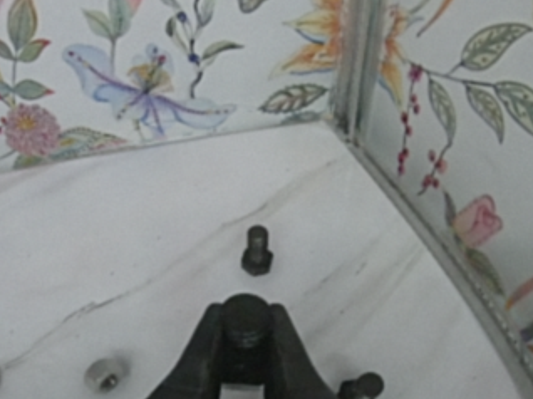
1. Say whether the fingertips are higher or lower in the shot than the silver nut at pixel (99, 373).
Higher.
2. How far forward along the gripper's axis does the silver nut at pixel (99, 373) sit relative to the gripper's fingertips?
1.5cm.
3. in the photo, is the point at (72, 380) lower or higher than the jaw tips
Lower.
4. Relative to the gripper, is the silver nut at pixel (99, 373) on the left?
Yes.
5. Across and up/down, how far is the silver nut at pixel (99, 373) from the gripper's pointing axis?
Left: 8.5cm, then down: 9.3cm.
